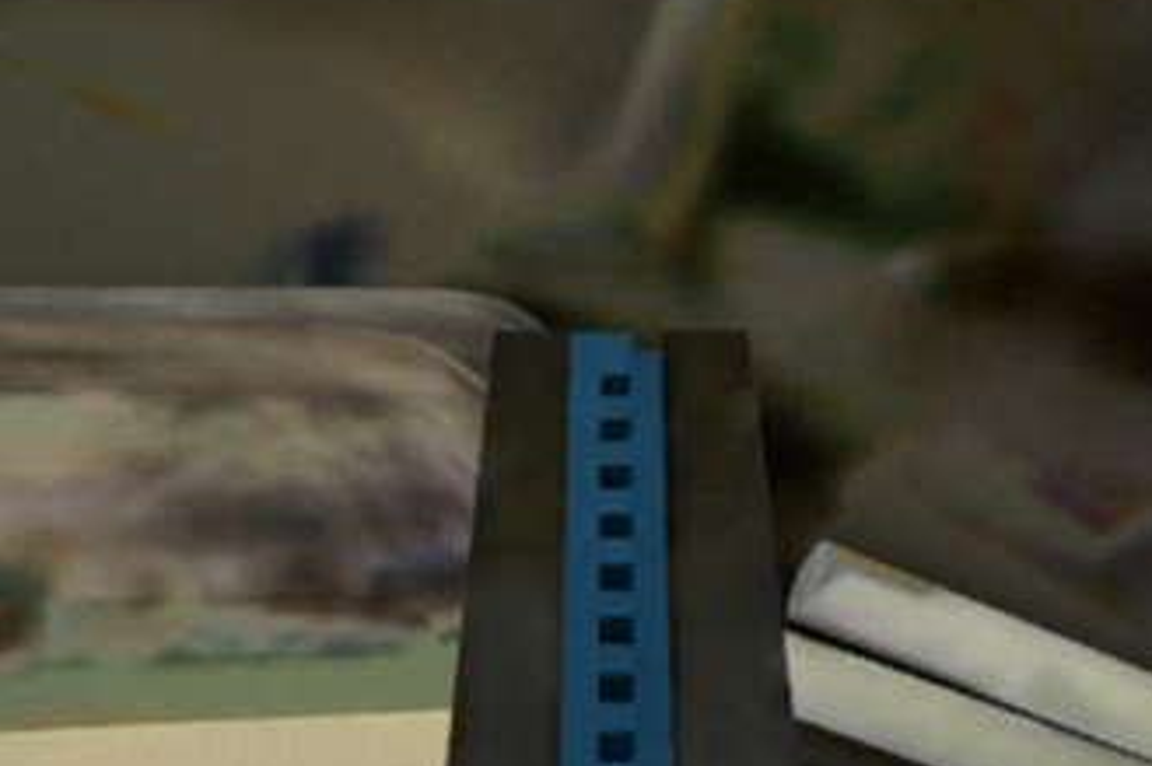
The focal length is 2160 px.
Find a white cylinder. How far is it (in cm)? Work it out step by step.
Position in the image: (1003, 673)
Edge pixels: (1080, 730), (1109, 656)
Size in pixels = sqrt((1109 - 1080)^2 + (730 - 656)^2) = 79 px
Physical size ≈ 1.6 cm
Distance = focal length * physical size / size in pixels = 2160 * 1.6 / 79 = 43.7 cm
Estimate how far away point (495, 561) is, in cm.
12.8
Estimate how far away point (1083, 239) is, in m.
0.424
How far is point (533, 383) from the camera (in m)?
0.140
